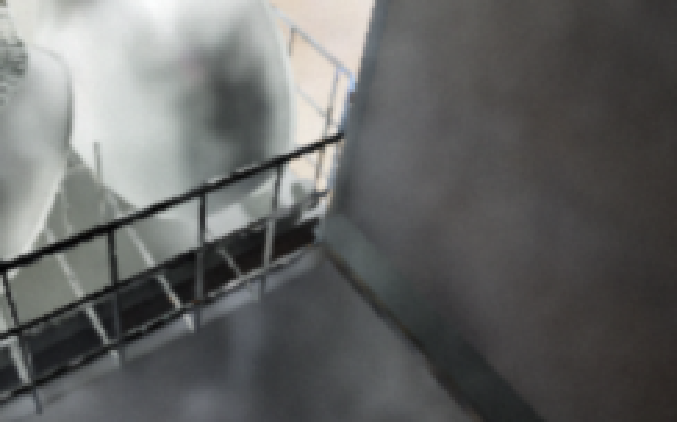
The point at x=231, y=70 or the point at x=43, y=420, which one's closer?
point at x=231, y=70
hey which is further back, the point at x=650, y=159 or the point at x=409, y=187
point at x=409, y=187
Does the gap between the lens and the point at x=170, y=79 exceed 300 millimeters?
yes
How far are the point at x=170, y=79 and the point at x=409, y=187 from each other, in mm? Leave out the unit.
232
